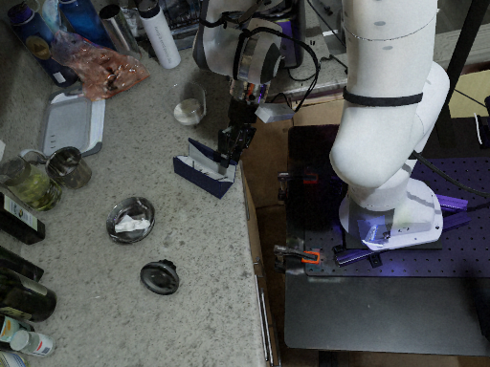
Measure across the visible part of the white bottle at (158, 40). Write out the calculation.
Real size: about 7.1 cm
Edge pixels: (151, 43), (172, 35)
Size in the image = sqrt((172 - 151)^2 + (43 - 35)^2) = 22 px
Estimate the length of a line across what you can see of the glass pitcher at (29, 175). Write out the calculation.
Real size: about 18.1 cm
Edge pixels: (9, 155), (57, 203)
Size in the image = sqrt((57 - 9)^2 + (203 - 155)^2) = 68 px
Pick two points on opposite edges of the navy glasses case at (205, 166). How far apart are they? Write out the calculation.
Real size: about 10.6 cm
Edge pixels: (195, 184), (214, 151)
Size in the image = sqrt((214 - 195)^2 + (184 - 151)^2) = 38 px
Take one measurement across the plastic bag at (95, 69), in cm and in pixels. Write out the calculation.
Real size: about 17.2 cm
Edge pixels: (85, 95), (105, 46)
Size in the image = sqrt((105 - 85)^2 + (95 - 46)^2) = 53 px
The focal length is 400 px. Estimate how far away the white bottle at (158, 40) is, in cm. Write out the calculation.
Depth = focal length * real size / size in the image = 400 * 7.1 / 22 = 129.1 cm
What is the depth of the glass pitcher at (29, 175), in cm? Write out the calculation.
Depth = focal length * real size / size in the image = 400 * 18.1 / 68 = 106.5 cm
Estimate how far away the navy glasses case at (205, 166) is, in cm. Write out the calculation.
Depth = focal length * real size / size in the image = 400 * 10.6 / 38 = 111.6 cm
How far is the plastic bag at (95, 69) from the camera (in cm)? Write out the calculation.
Depth = focal length * real size / size in the image = 400 * 17.2 / 53 = 129.8 cm
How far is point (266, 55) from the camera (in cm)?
79.1
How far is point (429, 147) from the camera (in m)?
1.041
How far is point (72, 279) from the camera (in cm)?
100.2
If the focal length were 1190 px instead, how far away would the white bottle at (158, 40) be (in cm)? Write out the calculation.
Depth = focal length * real size / size in the image = 1190 * 7.1 / 22 = 384.0 cm
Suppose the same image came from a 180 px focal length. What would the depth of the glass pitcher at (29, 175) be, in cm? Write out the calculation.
Depth = focal length * real size / size in the image = 180 * 18.1 / 68 = 47.9 cm
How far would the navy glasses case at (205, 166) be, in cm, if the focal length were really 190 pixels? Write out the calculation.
Depth = focal length * real size / size in the image = 190 * 10.6 / 38 = 53.0 cm
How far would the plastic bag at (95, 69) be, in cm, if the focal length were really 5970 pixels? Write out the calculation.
Depth = focal length * real size / size in the image = 5970 * 17.2 / 53 = 1937.4 cm
